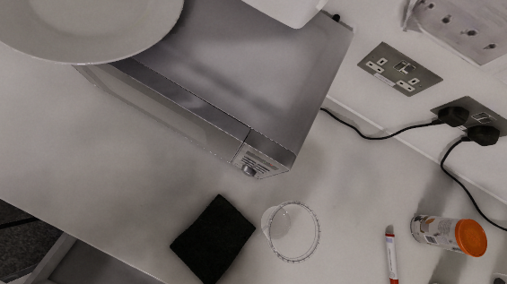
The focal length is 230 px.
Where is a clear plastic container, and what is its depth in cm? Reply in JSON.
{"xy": [285, 236], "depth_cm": 52.0}
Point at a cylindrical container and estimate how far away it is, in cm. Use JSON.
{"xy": [432, 229], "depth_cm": 54.5}
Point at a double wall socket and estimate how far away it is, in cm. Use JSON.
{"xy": [415, 77], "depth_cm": 47.2}
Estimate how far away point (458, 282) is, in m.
0.595
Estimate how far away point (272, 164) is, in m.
0.341
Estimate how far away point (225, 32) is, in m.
0.353
